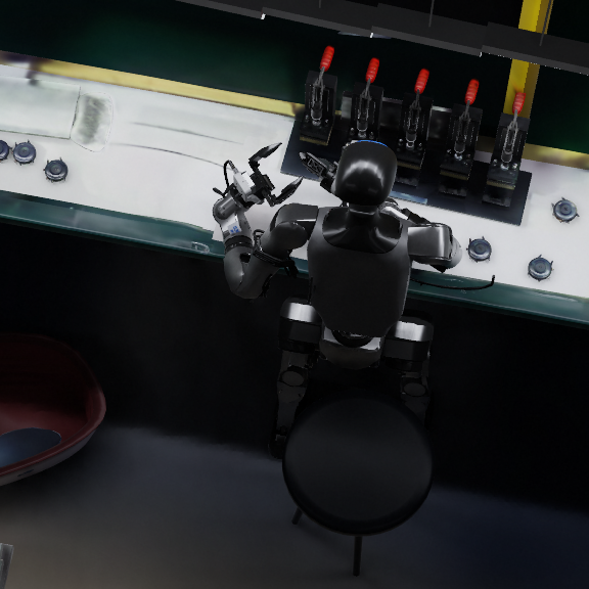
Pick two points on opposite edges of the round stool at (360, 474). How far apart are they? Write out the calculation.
Actual size ≈ 33.7 cm
Edges: (297, 416), (408, 518)
Size in pixels = √((408 - 297)² + (518 - 416)²) = 151 px
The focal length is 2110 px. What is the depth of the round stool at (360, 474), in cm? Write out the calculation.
Distance from the camera = focal length · actual size / size in pixels = 2110 · 33.7 / 151 = 470.9 cm
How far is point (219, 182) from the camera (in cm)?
456.6
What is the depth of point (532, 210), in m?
4.534
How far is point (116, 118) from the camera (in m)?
4.633
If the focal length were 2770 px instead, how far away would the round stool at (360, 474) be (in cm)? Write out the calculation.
Distance from the camera = focal length · actual size / size in pixels = 2770 · 33.7 / 151 = 618.2 cm
